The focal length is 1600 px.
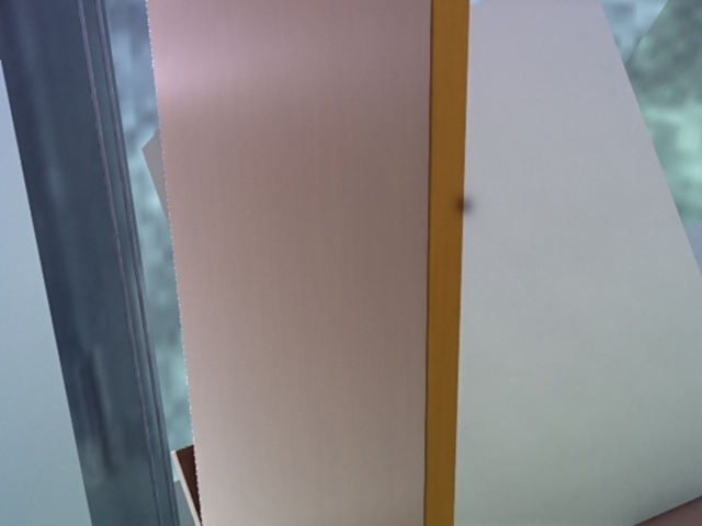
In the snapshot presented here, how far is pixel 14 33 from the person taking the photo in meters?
0.943

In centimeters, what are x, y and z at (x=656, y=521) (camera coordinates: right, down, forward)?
(10.7, 9.1, 56.2)

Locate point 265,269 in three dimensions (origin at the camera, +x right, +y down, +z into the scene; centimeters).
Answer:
(-2.4, 0.2, 45.4)

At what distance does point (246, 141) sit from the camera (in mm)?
436

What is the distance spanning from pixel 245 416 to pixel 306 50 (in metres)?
0.174

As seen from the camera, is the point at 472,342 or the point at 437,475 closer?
the point at 437,475

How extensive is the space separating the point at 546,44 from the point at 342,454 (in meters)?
0.214

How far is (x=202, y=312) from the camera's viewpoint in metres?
0.527

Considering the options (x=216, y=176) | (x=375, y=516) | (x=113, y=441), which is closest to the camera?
(x=375, y=516)

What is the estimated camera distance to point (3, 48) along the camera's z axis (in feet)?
3.099

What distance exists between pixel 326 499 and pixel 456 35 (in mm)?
189

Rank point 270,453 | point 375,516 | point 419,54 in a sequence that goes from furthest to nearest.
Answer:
point 270,453 > point 375,516 > point 419,54

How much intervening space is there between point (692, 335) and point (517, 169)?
0.091 m

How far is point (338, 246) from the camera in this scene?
0.397 metres

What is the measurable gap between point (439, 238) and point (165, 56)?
160 millimetres

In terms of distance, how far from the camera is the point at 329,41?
363mm

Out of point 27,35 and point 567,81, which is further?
point 27,35

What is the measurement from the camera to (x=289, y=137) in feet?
1.330

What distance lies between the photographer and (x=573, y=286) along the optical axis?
57.8 centimetres

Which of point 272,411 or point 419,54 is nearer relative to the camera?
point 419,54

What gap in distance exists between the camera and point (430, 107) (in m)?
0.327

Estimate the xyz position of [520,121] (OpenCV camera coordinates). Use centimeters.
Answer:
(6.2, -5.2, 58.2)

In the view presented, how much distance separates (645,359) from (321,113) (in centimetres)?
24.3
